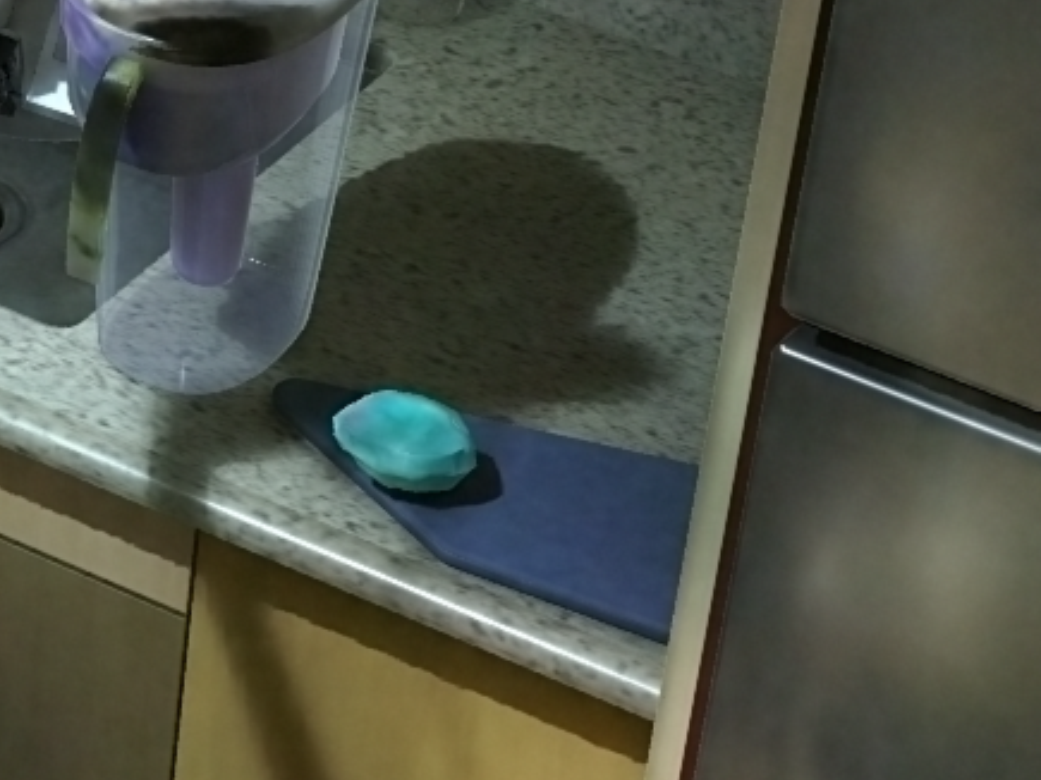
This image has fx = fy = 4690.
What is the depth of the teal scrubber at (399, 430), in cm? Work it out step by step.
Physical size ≈ 6.8 cm
Opposite edges: (366, 397), (454, 485)
Size in pixels = √((454 - 366)² + (485 - 397)²) = 124 px
Depth = focal length × physical size / size in pixels = 4690 × 6.8 / 124 = 257.2 cm
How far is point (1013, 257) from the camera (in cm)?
206.3
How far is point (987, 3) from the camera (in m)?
2.01
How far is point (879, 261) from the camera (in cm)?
210.3
